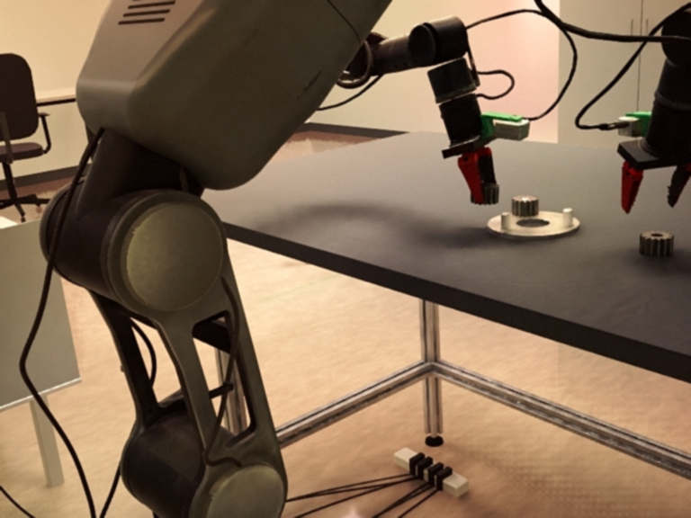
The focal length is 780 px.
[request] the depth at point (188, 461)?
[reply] I'd say 0.85 m.
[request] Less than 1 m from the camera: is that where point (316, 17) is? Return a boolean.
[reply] True
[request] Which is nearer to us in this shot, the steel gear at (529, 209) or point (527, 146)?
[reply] The nearer one is the steel gear at (529, 209).
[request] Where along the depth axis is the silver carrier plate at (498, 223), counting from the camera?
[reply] It's about 1.20 m away.
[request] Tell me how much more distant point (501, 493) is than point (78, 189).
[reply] About 1.23 m further away.
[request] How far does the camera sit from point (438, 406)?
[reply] 2.25 m.
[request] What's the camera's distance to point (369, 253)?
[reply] That's 1.13 m.
